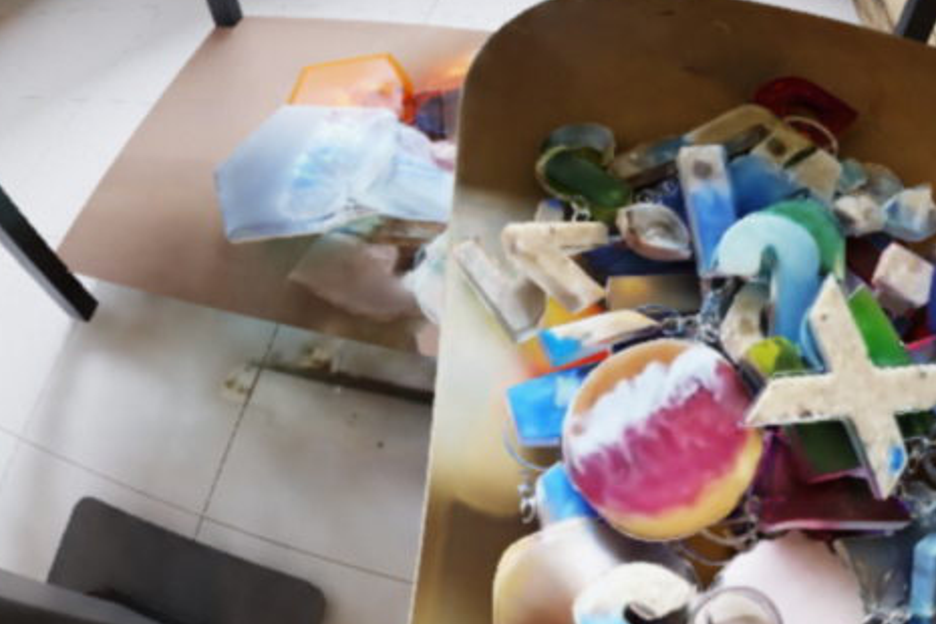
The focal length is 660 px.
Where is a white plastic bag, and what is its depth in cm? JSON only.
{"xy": [270, 172], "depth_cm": 86.3}
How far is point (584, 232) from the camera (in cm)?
20.4
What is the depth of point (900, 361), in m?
0.144
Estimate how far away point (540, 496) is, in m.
0.163
